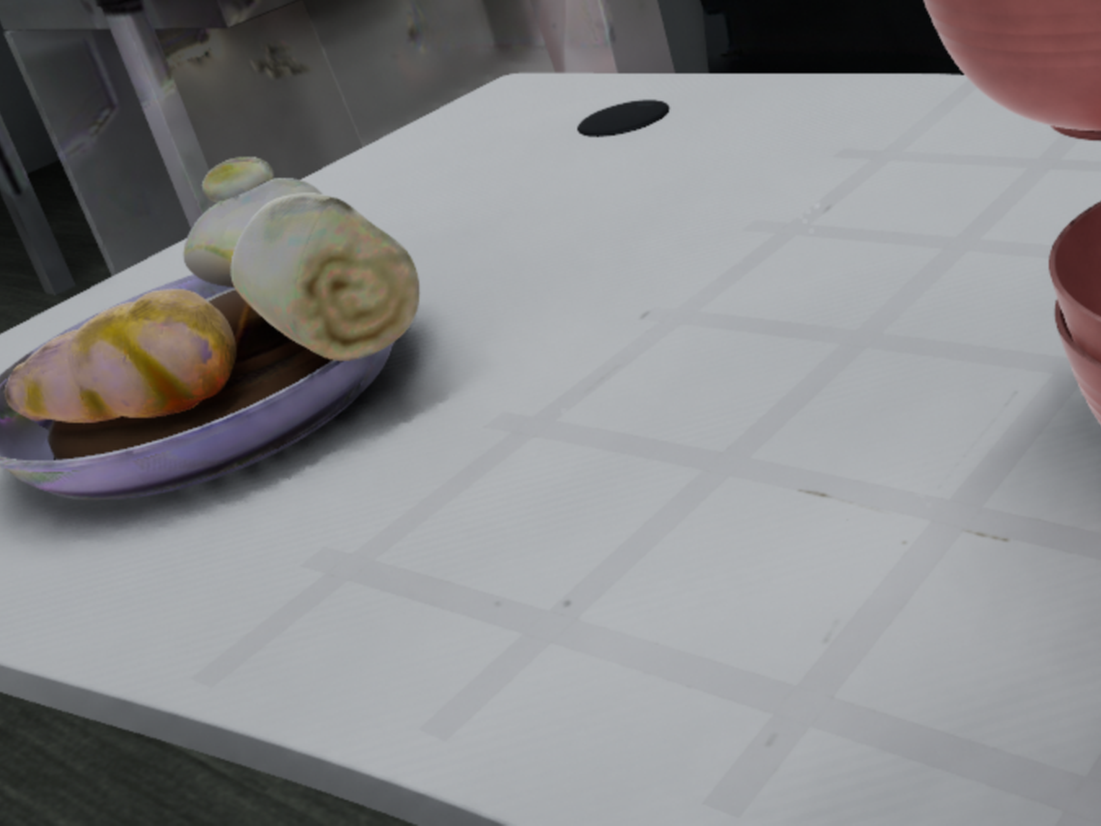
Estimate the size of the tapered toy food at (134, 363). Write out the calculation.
True span ~ 9.7 cm
Edge pixels: (17, 411), (229, 326)
Span in pixels = sqrt((229 - 17)**2 + (411 - 326)**2) = 228 px
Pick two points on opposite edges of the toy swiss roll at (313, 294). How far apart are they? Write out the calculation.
True span ~ 5.7 cm
Edge pixels: (284, 334), (368, 222)
Span in pixels = sqrt((368 - 284)**2 + (334 - 222)**2) = 140 px
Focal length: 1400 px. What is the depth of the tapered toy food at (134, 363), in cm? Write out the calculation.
Depth = focal length * true span / span in pixels = 1400 * 9.7 / 228 = 59.6 cm
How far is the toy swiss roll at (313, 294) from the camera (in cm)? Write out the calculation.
Depth = focal length * true span / span in pixels = 1400 * 5.7 / 140 = 57.0 cm
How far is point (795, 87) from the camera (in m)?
0.877
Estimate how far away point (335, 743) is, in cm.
40.6
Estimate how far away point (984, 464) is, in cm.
46.2
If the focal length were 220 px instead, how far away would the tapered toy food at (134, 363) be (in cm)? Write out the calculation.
Depth = focal length * true span / span in pixels = 220 * 9.7 / 228 = 9.4 cm
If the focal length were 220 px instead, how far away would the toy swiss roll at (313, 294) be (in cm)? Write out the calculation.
Depth = focal length * true span / span in pixels = 220 * 5.7 / 140 = 9.0 cm
